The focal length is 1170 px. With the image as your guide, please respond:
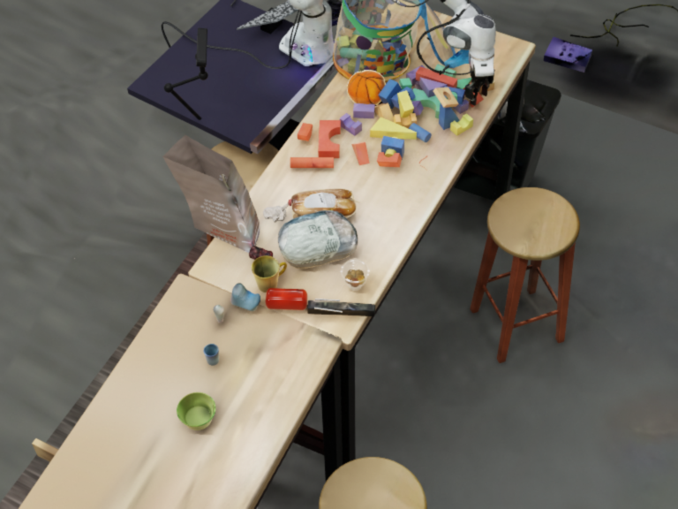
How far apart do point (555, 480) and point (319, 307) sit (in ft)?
4.423

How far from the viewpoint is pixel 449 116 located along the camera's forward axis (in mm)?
4122

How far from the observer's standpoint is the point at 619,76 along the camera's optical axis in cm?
574.2

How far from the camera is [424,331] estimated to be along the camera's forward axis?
4.855 m

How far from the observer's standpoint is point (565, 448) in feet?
14.803

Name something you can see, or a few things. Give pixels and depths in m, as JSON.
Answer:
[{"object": "large wrapped package", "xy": [329, 246], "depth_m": 3.744}, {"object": "stool", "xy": [522, 224], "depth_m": 4.313}, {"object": "brown paper bag", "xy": [210, 173], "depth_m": 3.811}, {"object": "yellow triangle block", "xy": [381, 131], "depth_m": 4.119}]

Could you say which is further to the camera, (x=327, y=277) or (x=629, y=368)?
(x=629, y=368)

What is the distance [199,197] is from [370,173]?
2.109 feet

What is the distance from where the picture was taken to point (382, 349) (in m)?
4.806

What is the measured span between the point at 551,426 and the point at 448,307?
26.50 inches

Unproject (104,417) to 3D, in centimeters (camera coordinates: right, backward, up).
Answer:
(-70.0, -347.7, -48.7)

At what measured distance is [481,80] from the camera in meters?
4.113

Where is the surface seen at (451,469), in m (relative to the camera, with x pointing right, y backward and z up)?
(0.428, -4.467, -0.818)

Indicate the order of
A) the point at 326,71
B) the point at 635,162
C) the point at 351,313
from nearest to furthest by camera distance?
the point at 351,313, the point at 326,71, the point at 635,162

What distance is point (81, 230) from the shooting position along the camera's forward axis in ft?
17.166

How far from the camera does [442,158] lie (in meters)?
4.084

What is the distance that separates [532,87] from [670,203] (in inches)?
33.39
